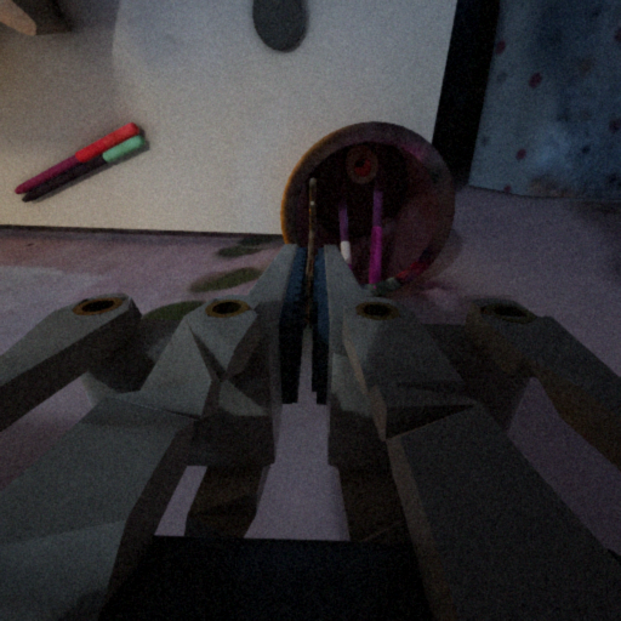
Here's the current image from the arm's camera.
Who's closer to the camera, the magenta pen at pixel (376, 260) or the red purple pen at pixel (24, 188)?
The magenta pen
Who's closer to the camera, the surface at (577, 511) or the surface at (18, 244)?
The surface at (577, 511)
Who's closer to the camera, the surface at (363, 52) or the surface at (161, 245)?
The surface at (363, 52)
